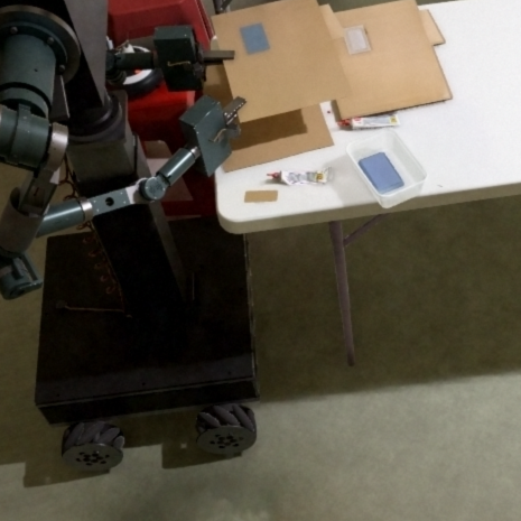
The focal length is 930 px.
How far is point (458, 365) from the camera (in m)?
2.62
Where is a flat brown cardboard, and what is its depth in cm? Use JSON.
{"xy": [307, 28], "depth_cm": 213.2}
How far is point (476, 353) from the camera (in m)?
2.64
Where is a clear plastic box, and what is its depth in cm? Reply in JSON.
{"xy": [413, 185], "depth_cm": 191.7}
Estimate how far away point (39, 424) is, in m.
2.62
